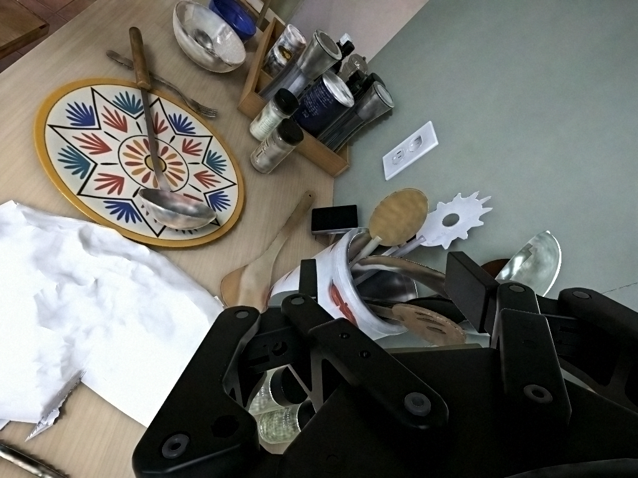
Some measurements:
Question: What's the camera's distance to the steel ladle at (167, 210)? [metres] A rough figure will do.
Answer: That's 0.39 m.

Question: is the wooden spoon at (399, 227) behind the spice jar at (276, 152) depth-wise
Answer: nope

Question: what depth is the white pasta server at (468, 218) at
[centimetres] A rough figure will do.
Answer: That's 41 cm.

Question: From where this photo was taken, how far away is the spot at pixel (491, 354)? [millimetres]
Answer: Roughly 93 mm from the viewpoint.

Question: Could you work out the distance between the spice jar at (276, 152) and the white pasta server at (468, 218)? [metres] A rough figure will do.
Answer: About 0.34 m.

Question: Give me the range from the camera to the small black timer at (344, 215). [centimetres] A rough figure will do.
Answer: That's 65 cm.

